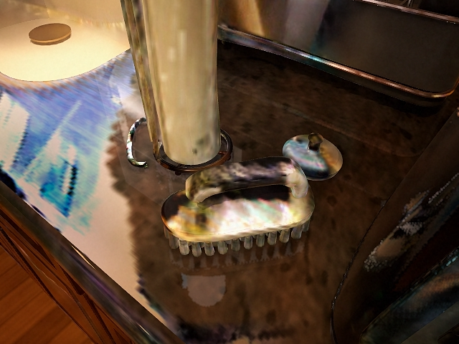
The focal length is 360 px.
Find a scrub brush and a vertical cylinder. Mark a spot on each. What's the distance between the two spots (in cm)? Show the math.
Scrub brush: at (207, 203), depth ≈ 28.1 cm
Vertical cylinder: at (140, 63), depth ≈ 27.3 cm
Difference in the image plane ≈ 11.7 cm
Depth difference = 28.1 − 27.3 = 0.8 cm
Straight-line distance = √(difference in the image plane² + depth difference²) = √(11.7² + 0.8²) = 11.7 cm
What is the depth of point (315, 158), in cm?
33.7
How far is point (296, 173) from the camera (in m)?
0.261
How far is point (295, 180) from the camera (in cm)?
26.2
